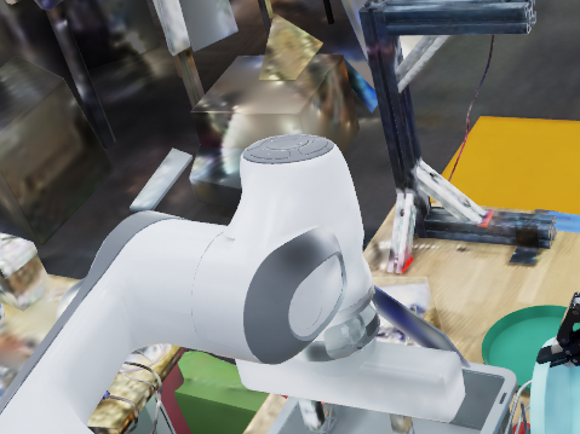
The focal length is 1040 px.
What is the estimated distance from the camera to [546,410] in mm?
1235

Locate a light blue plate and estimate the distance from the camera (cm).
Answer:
(570, 420), 131.8 cm

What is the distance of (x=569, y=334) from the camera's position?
115.2cm

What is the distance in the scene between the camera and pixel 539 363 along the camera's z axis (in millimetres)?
1200

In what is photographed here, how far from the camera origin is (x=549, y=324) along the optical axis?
165.1 cm

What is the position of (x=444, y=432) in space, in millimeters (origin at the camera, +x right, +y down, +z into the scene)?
(229, 317, 1520)

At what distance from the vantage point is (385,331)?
1698 mm

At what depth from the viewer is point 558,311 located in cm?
165.4

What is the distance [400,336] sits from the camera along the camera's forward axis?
5.516ft

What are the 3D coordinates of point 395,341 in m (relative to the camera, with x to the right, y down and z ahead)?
(0.170, 0.201, 1.675)

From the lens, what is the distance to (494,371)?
4.702ft
